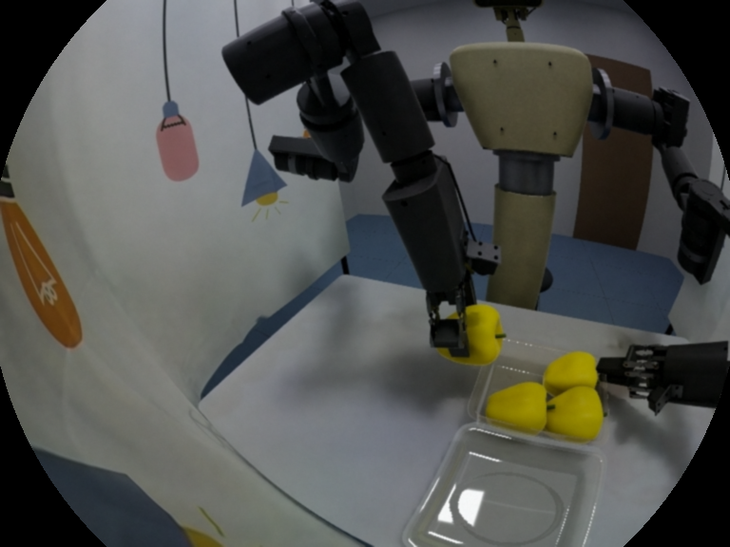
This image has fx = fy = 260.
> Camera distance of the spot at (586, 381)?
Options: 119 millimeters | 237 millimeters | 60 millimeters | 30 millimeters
237 millimeters
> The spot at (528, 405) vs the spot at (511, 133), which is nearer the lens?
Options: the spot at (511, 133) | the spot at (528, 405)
the spot at (528, 405)
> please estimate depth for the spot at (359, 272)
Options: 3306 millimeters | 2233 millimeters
2233 millimeters
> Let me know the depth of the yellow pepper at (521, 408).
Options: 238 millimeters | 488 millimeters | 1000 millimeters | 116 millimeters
238 millimeters
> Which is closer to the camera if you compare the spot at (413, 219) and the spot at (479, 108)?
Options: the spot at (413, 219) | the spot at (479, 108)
the spot at (413, 219)
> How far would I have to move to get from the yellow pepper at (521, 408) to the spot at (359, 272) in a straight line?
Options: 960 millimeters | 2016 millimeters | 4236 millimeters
2016 millimeters
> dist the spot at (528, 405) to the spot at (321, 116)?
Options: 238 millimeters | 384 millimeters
384 millimeters
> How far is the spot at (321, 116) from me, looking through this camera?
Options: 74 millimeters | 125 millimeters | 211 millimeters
211 millimeters
